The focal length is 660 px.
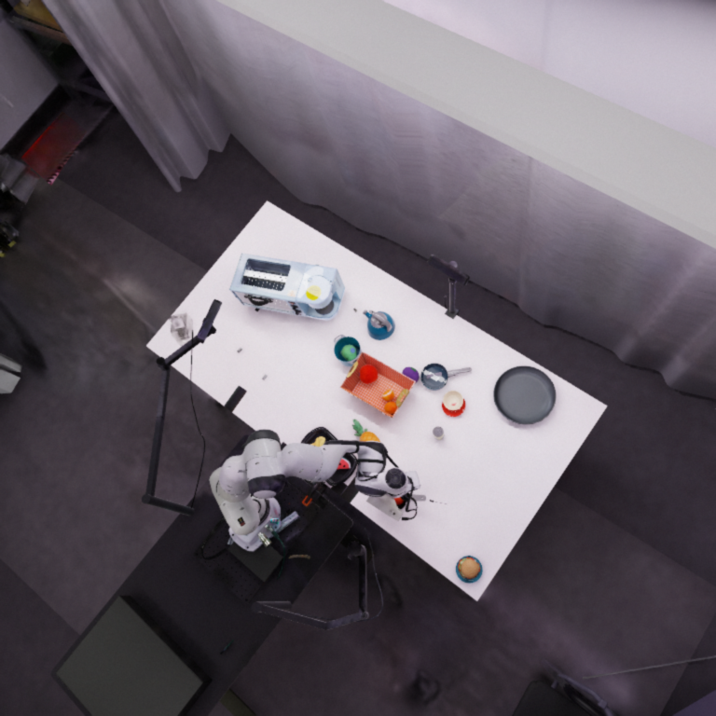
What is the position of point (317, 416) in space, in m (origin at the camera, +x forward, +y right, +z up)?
(2.793, -0.173, -0.248)

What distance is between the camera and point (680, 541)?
307.5cm

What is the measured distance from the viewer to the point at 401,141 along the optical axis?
282.1 centimetres

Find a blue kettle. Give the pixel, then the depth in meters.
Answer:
(381,335), 2.824 meters

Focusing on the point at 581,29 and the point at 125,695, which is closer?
the point at 581,29

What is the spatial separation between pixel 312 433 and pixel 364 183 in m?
1.389

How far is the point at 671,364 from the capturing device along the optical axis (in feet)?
10.334

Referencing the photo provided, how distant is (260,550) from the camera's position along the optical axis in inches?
100.96

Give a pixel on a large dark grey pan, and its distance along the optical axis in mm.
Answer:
(522, 397), 2658 mm

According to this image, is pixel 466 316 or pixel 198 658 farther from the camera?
pixel 466 316

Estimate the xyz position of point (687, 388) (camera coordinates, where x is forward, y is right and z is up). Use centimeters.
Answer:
(319.9, 160.6, -14.8)

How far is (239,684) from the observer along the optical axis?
3206mm

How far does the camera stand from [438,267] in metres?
2.484

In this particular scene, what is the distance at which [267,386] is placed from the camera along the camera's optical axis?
9.454ft

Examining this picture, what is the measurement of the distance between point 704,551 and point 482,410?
1.344 meters

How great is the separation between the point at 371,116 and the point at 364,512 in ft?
5.428

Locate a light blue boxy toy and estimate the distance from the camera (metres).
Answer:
[324,284], 2.762 metres

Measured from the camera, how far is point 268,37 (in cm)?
272.9

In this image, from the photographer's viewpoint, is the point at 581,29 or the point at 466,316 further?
the point at 466,316

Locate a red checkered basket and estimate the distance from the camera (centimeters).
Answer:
[403,383], 273.2 centimeters

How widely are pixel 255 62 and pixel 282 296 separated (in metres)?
1.065
